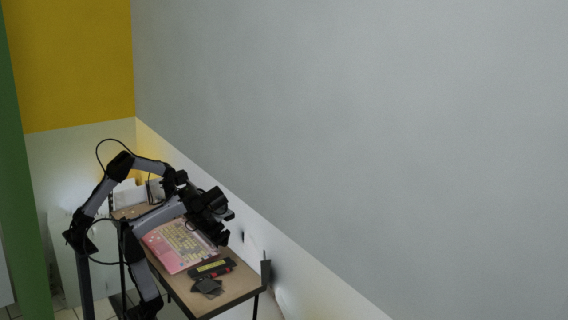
What distance separates the long black box at pixel (225, 262) from the point at (49, 227)? Report lengths in m. Roughly is fine.
around 1.3 meters

What distance separates the point at (175, 207) from the point at (141, 319)? Report lengths in m. Roughly is fine.
around 0.5 meters

What distance separates the point at (166, 204) from the point at (64, 290)? Report lengths in m. Roughly is fine.
around 1.6 meters

